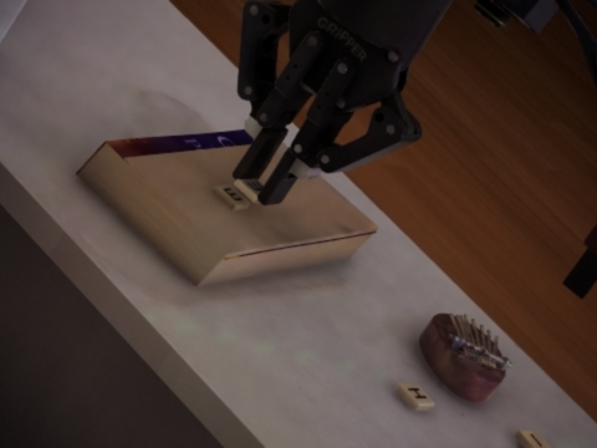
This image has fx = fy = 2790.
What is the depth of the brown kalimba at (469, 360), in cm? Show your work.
Physical size ≈ 6.1 cm
Edges: (425, 327), (500, 383)
Size in the image = √((500 - 425)² + (383 - 327)²) = 94 px
Distance from the camera = focal length × physical size / size in the image = 2790 × 6.1 / 94 = 181.1 cm
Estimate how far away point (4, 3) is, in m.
1.68
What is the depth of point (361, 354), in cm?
167.3
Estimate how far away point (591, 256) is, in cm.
202.5
